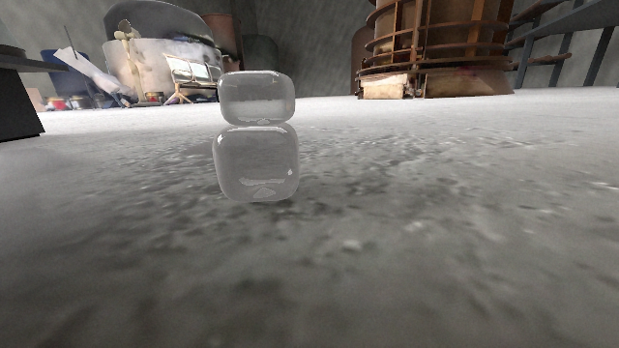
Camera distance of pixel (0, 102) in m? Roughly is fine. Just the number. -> 0.37
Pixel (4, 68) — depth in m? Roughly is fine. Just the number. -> 0.38
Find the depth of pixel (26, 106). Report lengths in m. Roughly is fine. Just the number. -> 0.41
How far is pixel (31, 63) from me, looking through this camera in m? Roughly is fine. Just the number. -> 0.38
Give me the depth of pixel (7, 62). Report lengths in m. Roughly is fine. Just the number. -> 0.34
